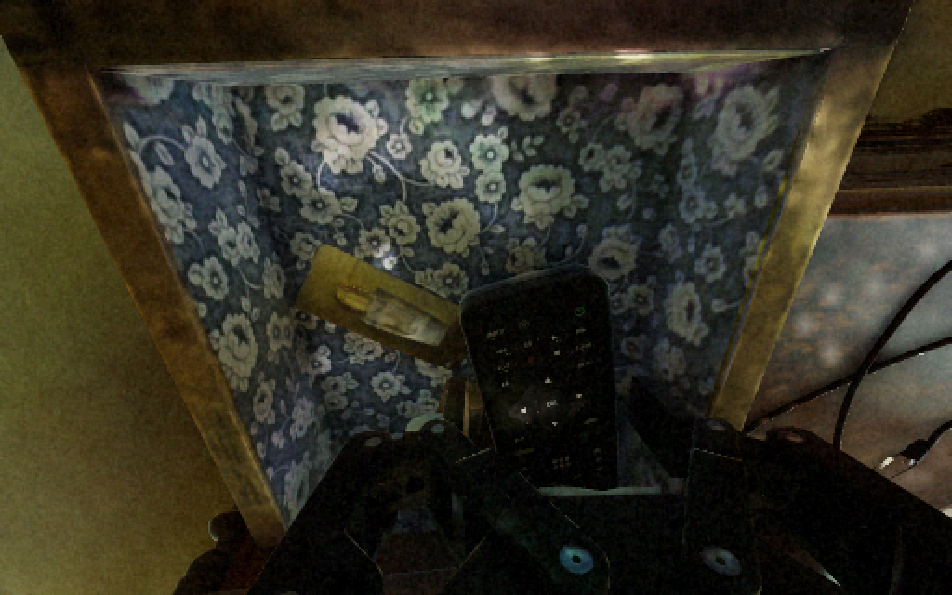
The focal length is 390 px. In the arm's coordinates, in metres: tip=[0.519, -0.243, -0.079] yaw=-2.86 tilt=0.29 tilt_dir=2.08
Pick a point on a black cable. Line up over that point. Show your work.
Black cable: at (878, 346)
Going straight down, the gripper lands at: (538, 367)
Gap right in the picture ≈ 0.215 m
Gap up in the picture ≈ -0.023 m (measured in the arm's xy plane; from this camera angle, the point appears above the landing spot)
Picture right, in the arm's axes = (cos(yaw), sin(yaw)) = (cos(-2.86), sin(-2.86)) = (-0.961, -0.278)
Picture up, in the arm's axes = (-sin(yaw), cos(yaw)) = (0.278, -0.961)
Move = gap right × picture right + gap up × picture up = 0.215 × (-0.961, -0.278) + (-0.023) × (0.278, -0.961) = (-0.213, -0.038) m
New position = tip + move = (0.519, -0.243) + (-0.213, -0.038) = (0.306, -0.281) m
Length of the move = √((-0.213)² + (-0.038)²) = 0.216 m
Lined up already (within 0.02 m)? 0.216 ≥ 0.02, so no
